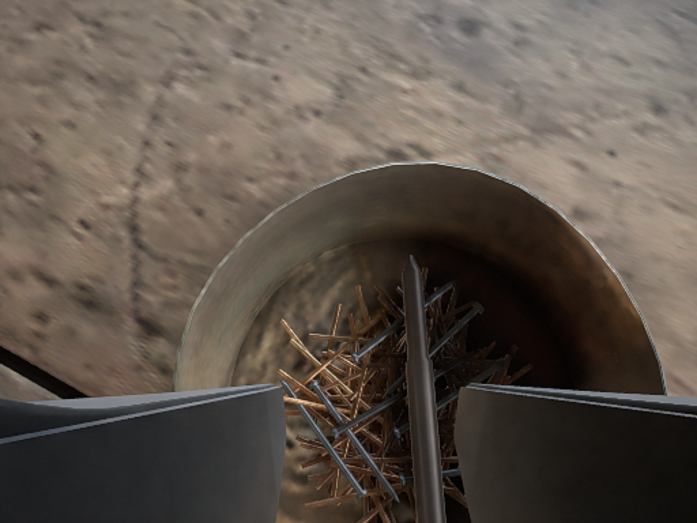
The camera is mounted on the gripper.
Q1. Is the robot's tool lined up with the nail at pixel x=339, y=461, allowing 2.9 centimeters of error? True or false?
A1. False

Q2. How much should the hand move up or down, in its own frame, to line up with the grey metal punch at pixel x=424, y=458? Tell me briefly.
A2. Approximately 5.3 centimeters down.

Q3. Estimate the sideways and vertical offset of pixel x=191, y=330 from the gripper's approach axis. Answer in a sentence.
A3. Go 4.0 centimeters left and 1.3 centimeters down.

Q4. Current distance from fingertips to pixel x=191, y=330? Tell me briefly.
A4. About 5.6 centimeters straight-line.

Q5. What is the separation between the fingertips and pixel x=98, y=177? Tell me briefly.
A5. About 14.8 centimeters.

